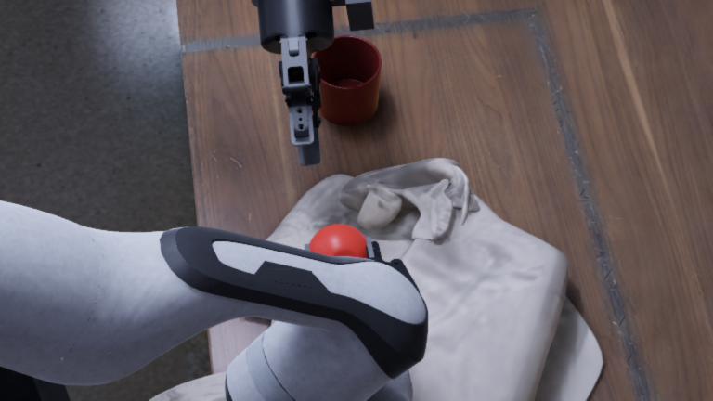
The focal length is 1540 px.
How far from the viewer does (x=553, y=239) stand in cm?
182.1

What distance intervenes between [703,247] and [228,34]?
665mm

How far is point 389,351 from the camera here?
3.868 ft

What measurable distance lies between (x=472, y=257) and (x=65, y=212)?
1.378m

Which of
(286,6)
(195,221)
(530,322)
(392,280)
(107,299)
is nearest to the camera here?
(107,299)

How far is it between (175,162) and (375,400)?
5.781 ft

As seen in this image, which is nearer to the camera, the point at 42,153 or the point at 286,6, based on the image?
the point at 286,6

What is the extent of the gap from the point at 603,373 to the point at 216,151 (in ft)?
1.792

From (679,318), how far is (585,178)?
0.712 ft

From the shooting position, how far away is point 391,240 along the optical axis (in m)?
1.740

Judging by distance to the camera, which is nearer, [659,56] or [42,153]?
[659,56]

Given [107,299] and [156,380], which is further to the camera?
[156,380]

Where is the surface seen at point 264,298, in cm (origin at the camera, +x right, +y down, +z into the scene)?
(-6.6, 7.0, 110.7)

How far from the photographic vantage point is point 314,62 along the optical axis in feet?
4.983

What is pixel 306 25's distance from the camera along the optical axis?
4.962 ft

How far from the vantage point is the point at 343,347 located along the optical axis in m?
1.178

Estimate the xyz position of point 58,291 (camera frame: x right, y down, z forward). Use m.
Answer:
(-0.196, 0.060, 1.013)

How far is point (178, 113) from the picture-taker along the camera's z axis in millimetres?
3041

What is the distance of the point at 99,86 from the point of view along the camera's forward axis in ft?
10.111

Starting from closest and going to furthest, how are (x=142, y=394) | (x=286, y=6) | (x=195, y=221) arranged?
(x=286, y=6) < (x=142, y=394) < (x=195, y=221)

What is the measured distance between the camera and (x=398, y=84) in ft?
6.421

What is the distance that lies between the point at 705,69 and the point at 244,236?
1.000 m

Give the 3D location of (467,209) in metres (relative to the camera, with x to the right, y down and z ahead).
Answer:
(0.125, 0.010, 1.740)
